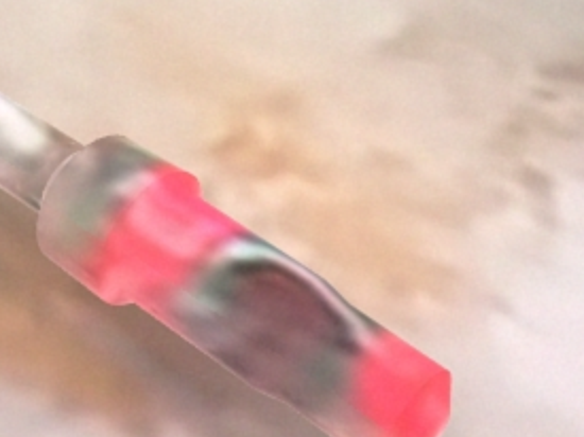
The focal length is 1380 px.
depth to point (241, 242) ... 41.7 centimetres.
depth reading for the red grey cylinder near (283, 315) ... 40.0 centimetres.
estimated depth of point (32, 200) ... 45.1 centimetres.
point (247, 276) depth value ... 40.8 centimetres.
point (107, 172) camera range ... 42.9 centimetres.
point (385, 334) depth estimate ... 40.1 centimetres.
